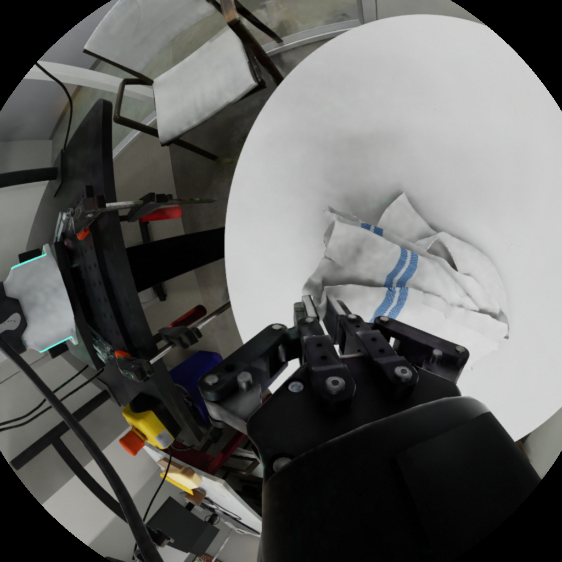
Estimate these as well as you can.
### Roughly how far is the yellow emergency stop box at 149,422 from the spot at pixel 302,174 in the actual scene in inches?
16.9

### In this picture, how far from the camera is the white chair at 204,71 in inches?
20.5

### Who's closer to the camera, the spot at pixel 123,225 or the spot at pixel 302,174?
spot at pixel 302,174

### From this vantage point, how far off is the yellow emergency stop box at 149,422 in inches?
10.4

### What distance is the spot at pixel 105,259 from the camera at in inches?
9.5

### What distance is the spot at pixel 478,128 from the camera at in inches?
6.4

